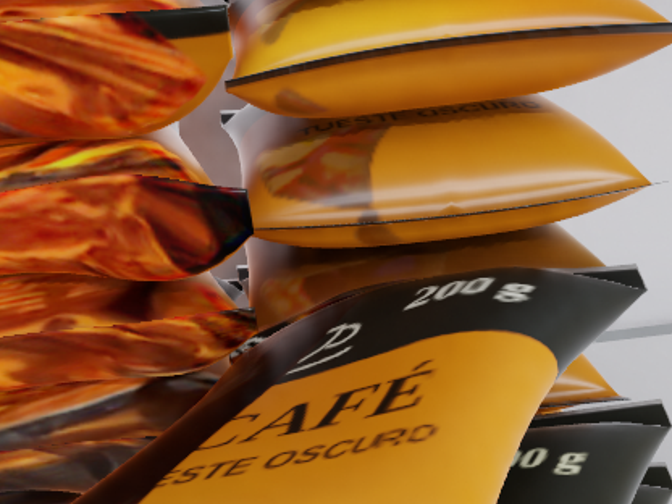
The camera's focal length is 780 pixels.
[request] Checking: how far is the spot at (x=551, y=244) from my camera right now? Measure in cm. Return JSON.
[reply] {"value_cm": 24.7}
[request] Which of the orange coffee bag at (x=349, y=424) and the spot at (x=598, y=157) is the camera farther from? Return JSON.
[reply] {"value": "spot at (x=598, y=157)"}
[request] I need the actual distance from the orange coffee bag at (x=349, y=424) to the spot at (x=551, y=244), not the on-screen one. Measure in cm. Return JSON.
[reply] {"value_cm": 11.3}
[request] Need to know if the spot at (x=176, y=299) is further from the camera than the spot at (x=110, y=37). Return JSON.
[reply] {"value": true}
